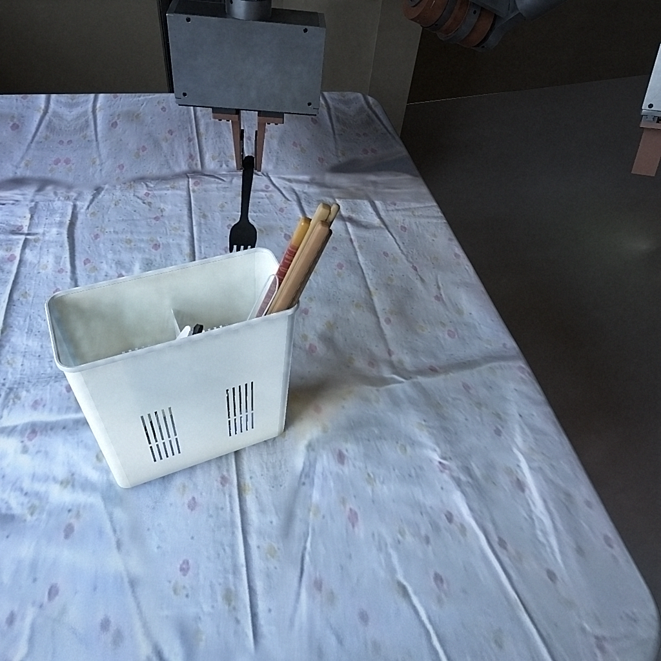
Q1. At what distance from the camera does the spot at <203, 47> appear in inches? Leave out the unit.
A1. 20.2

Q2. How far is the clear plastic spoon at <272, 284> from me, looking through this camera in inches? Leave out the unit.
A2. 13.3

Q3. Where along the depth axis is the white plastic utensil holder at <96, 376>, counting from the camera in inches? Leave out the unit.
A3. 12.7

Q4. Report the point-to-point distance between the spot at <348, 73> and the spot at <114, 62>. Measure in inches. Leave out the unit.
A4. 33.4

